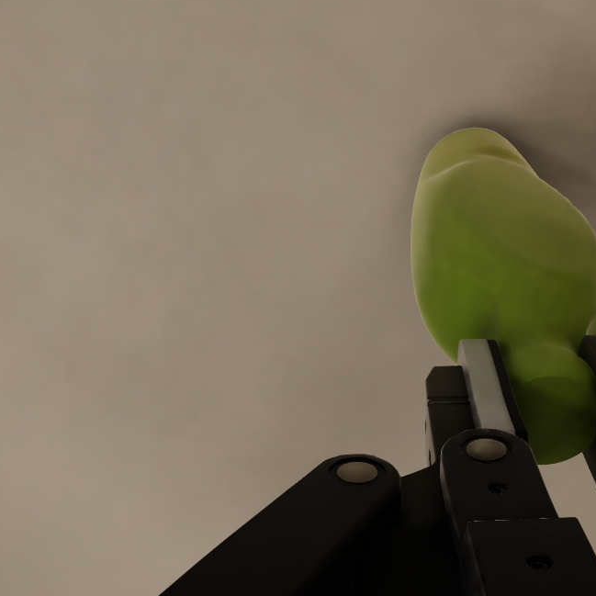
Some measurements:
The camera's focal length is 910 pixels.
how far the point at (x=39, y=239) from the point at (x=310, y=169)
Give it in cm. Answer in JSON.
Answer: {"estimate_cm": 8.6}
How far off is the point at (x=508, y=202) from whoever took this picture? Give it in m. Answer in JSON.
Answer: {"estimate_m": 0.197}
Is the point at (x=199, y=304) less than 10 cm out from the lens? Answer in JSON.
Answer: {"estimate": false}
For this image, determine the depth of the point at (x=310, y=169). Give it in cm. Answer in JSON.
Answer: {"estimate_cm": 26.5}
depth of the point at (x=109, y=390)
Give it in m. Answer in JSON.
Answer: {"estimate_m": 0.306}
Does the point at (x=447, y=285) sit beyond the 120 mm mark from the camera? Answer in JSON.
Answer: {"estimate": true}
